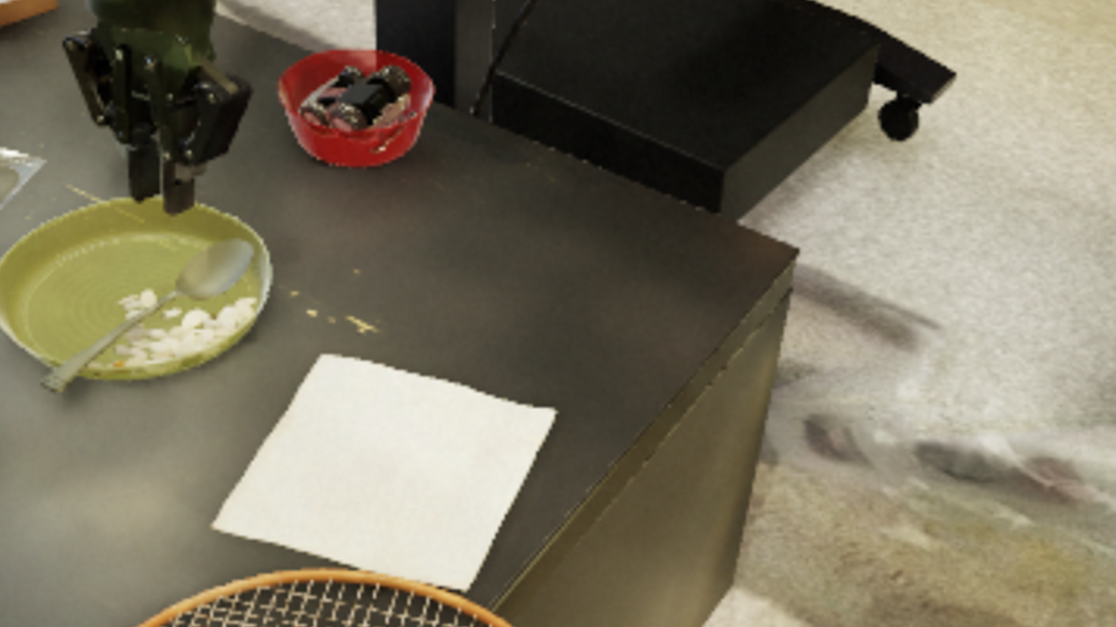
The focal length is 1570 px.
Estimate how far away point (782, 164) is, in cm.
182.7
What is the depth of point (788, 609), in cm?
146.0
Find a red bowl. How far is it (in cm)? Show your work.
Position in the image: (399, 136)
Opposite edges: (285, 108), (428, 108)
Apparent size = 428 - 285 = 143 px
True size ≈ 11.3 cm
Depth = focal length × true size / apparent size = 1570 × 11.3 / 143 = 124.1 cm
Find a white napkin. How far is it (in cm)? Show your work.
Position in the image: (440, 446)
Opposite edges: (268, 439), (510, 504)
Apparent size = √((510 - 268)² + (504 - 439)²) = 251 px
True size ≈ 16.4 cm
Depth = focal length × true size / apparent size = 1570 × 16.4 / 251 = 102.6 cm
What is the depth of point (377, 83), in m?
1.236
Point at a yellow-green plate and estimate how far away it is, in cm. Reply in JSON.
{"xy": [39, 296], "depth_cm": 108.6}
